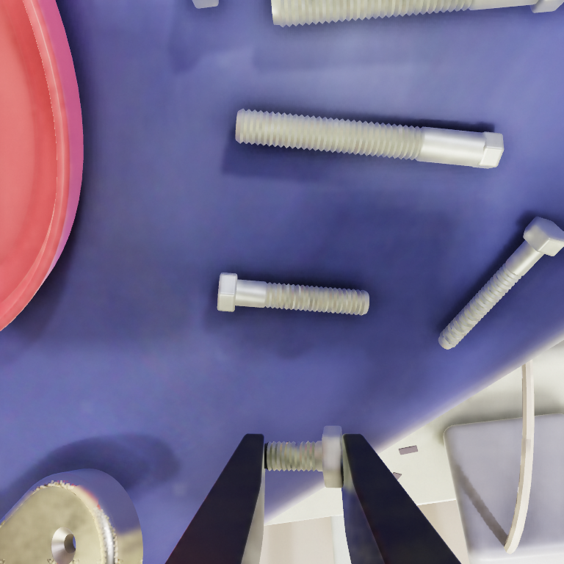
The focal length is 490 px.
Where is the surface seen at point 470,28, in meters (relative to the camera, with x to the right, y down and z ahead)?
(0.030, -0.040, 0.078)

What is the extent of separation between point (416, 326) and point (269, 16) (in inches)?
2.82

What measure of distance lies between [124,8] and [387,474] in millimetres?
89

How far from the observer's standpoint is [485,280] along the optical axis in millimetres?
107

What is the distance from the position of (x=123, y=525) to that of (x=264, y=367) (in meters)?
0.055

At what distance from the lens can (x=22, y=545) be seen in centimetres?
13.3

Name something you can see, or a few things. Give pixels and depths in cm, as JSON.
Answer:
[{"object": "silver bolt", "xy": [321, 454], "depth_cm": 9.7}]

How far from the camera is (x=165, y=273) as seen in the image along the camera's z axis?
4.17 inches

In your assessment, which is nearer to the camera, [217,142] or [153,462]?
[217,142]

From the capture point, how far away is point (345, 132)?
83 mm

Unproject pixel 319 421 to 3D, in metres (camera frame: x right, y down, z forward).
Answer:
(0.010, 0.038, 0.134)

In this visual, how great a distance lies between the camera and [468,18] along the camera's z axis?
0.254 feet

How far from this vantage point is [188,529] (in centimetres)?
7.5

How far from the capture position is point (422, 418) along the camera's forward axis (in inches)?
5.38

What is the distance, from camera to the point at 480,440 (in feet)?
0.632

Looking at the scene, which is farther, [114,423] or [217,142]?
[114,423]

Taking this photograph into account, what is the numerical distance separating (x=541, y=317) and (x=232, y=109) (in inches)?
3.26

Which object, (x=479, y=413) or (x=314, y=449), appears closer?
(x=314, y=449)
